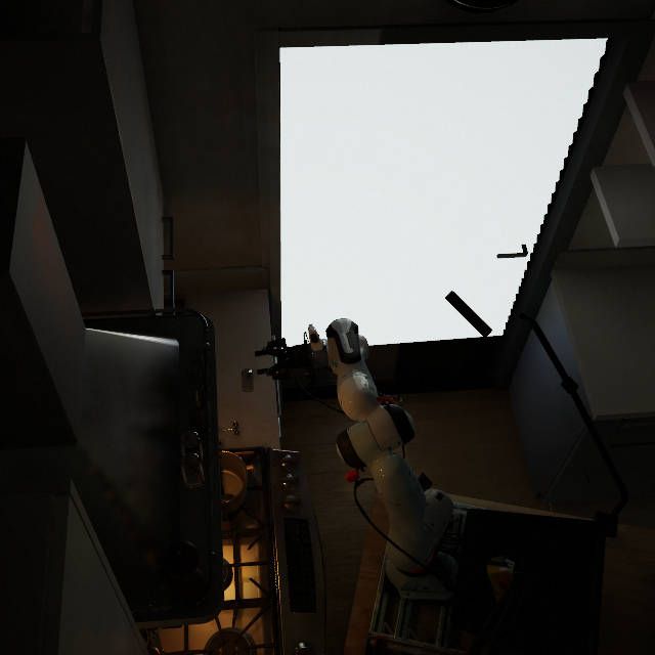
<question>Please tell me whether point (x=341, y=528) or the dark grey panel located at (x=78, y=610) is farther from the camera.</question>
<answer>point (x=341, y=528)</answer>
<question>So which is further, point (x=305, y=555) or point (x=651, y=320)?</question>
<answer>point (x=651, y=320)</answer>
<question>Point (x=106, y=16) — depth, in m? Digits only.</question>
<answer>1.72</answer>
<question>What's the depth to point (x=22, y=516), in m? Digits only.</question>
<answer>1.09</answer>
